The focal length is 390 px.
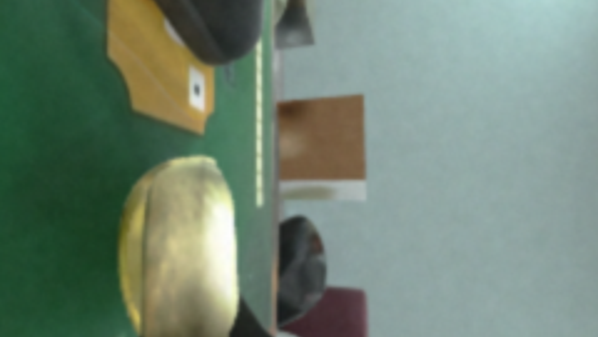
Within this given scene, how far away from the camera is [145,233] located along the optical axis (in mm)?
79

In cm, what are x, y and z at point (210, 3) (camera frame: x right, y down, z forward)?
(-7.9, -14.8, 34.0)

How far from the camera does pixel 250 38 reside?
419 mm

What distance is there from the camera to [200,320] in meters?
0.070

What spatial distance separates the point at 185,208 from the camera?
0.272ft

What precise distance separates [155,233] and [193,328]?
0.021 m

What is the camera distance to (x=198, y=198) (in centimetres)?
8.6

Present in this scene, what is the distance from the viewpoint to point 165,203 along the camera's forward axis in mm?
84

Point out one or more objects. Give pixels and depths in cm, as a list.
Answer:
- pale yellow slide (158, 265): 7.3 cm

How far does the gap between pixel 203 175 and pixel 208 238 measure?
0.022m

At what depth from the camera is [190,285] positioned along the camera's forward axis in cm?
7.2

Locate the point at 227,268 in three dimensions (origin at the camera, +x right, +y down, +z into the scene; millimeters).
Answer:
(-15, 21, 80)

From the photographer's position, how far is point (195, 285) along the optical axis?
72 millimetres
